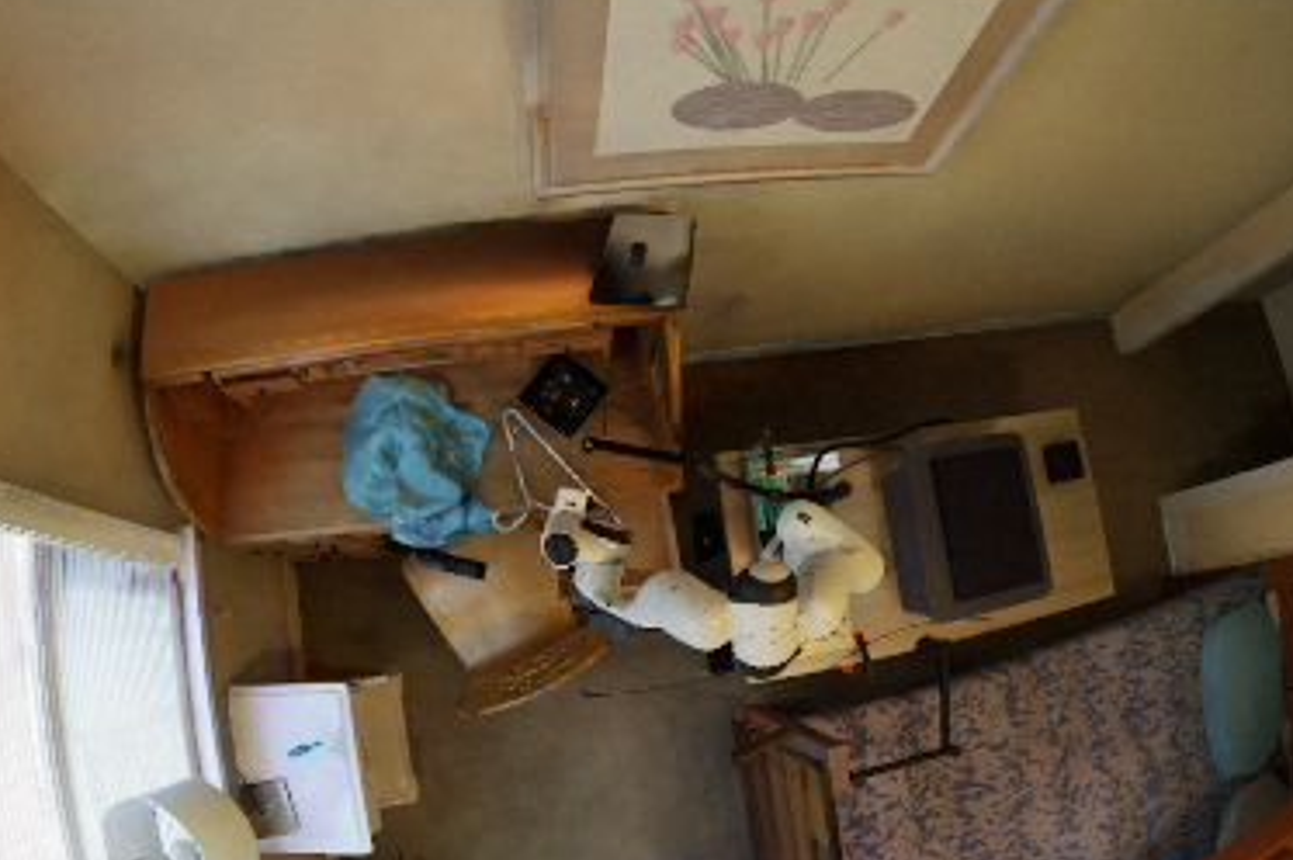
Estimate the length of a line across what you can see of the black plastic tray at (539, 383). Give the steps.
Real size ≈ 17.1 cm
Edge pixels: (537, 372), (589, 413)
Size in the image = √((589 - 537)² + (413 - 372)²) = 66 px
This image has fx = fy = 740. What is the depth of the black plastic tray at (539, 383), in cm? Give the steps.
Depth = focal length × real size / size in the image = 740 × 17.1 / 66 = 191.7 cm
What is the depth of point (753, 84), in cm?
125.6
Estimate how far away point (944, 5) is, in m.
1.081
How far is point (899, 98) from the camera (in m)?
1.342
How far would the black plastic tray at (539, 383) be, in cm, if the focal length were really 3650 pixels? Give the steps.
Depth = focal length × real size / size in the image = 3650 × 17.1 / 66 = 945.7 cm
